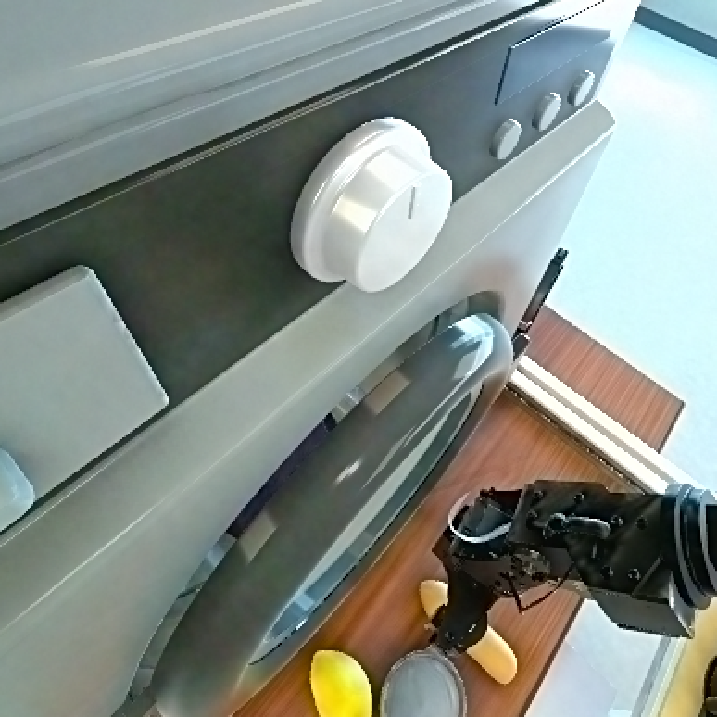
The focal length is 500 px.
the camera and the washing machine door at (377, 471) less than 10 cm apart? Return a boolean. false
Say the depth of point (125, 288). A rough figure will do. about 10 cm
Camera distance of the grey washing machine soap drawer at (26, 378)? A rough figure will do. about 10 cm
